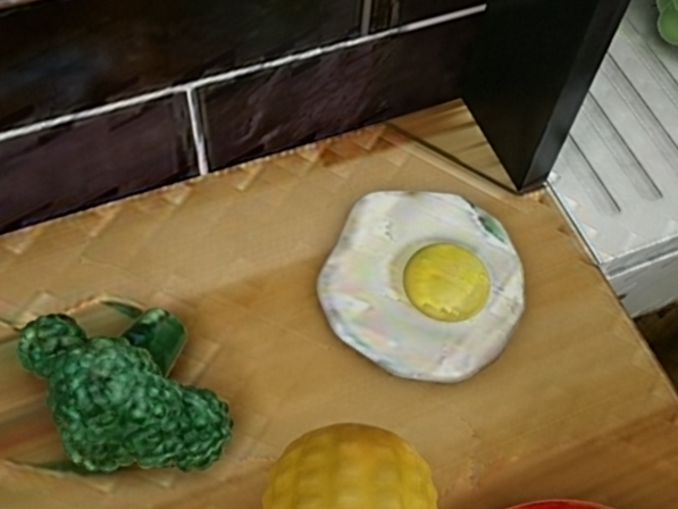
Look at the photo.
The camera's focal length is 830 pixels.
the toy fried egg located at (441, 324) camera range = 268 millimetres.
camera range to the point at (637, 17) = 349 millimetres.
distance camera to the yellow corn located at (344, 491) = 141 millimetres.
